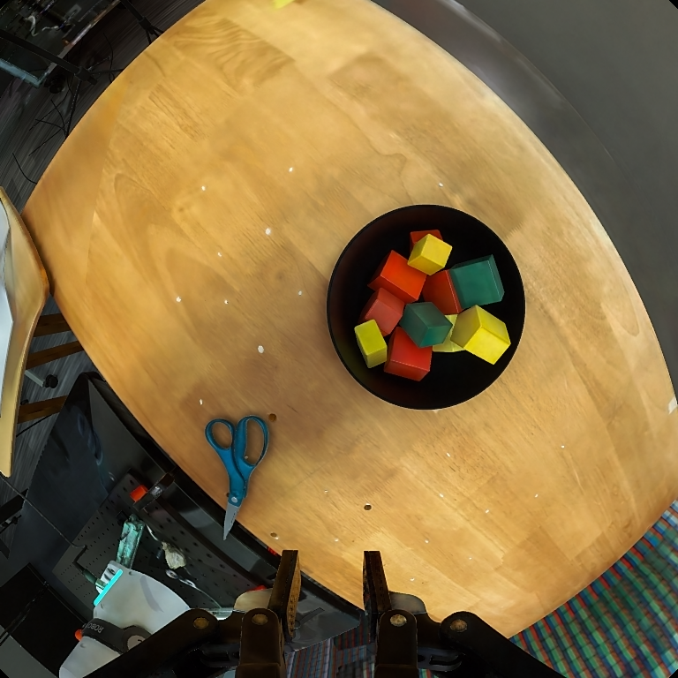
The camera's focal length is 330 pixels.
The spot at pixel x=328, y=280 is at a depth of 12.7 in.
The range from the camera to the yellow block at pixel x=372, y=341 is 10.4 in.
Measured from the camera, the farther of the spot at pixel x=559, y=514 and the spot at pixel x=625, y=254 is the spot at pixel x=625, y=254.
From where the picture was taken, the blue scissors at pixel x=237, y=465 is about 13.7 in away.
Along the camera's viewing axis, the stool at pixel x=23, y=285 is 12.3 in out.
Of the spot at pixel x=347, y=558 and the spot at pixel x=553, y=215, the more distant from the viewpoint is the spot at pixel x=347, y=558.
